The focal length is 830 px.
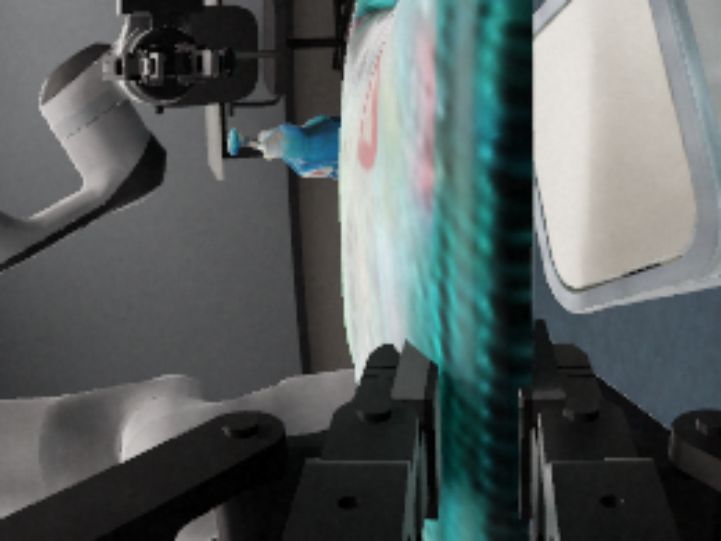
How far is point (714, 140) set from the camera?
0.832 feet

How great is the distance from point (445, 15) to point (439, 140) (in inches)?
0.75

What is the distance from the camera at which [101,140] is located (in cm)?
89.3

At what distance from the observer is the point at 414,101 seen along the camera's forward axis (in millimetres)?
131

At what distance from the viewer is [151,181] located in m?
0.931

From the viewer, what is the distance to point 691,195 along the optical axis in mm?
263

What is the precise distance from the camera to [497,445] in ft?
0.420

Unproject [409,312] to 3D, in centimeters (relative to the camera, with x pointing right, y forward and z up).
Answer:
(0.8, 14.3, -0.7)

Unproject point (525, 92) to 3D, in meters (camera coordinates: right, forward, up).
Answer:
(0.023, 0.114, 0.025)

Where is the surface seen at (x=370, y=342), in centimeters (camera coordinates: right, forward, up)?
(0.2, 17.5, -1.5)

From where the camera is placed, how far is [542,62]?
358mm

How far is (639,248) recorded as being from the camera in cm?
30.0

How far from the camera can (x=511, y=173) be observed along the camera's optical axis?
11.7 cm
